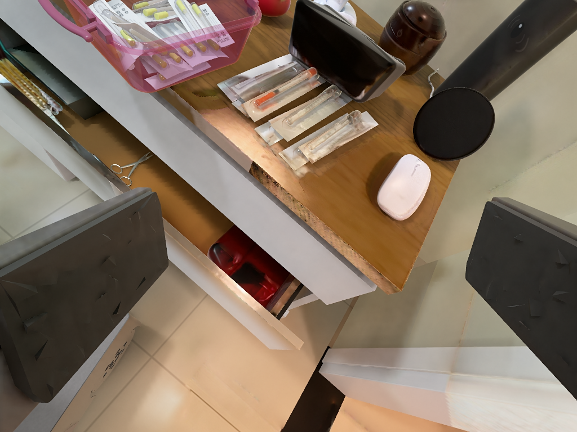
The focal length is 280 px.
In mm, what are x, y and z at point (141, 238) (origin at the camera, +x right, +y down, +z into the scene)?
(-37, 6, 70)

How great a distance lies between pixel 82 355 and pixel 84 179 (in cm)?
65.9

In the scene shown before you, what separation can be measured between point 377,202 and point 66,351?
1.140 feet

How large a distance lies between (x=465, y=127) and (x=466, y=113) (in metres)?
0.019

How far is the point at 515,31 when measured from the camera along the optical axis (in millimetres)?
383

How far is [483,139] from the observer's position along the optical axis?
0.395m

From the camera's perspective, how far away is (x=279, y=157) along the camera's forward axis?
0.335 metres

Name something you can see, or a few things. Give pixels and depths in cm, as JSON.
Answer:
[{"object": "black slab", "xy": [353, 59], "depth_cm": 35.3}, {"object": "syringe packet", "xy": [337, 133], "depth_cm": 35.6}, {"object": "dark brown round diffuser", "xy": [407, 35], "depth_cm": 44.2}, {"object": "white computer mouse", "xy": [409, 169], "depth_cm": 36.1}, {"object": "pink container", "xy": [141, 63], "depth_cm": 26.6}]

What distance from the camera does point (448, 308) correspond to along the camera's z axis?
2.462ft

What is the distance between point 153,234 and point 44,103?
71.6 cm

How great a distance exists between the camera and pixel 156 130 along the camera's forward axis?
0.418 m

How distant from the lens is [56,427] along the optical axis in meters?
0.598

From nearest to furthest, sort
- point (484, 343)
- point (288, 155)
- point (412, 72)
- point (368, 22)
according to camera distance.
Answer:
point (288, 155), point (412, 72), point (368, 22), point (484, 343)

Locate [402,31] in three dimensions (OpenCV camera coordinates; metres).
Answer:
(0.181, -0.295, 0.444)

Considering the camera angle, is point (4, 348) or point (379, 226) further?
point (379, 226)

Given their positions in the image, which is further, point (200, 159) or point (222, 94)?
point (200, 159)

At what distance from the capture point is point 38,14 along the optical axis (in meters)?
0.398

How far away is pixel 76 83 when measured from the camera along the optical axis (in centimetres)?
48.0
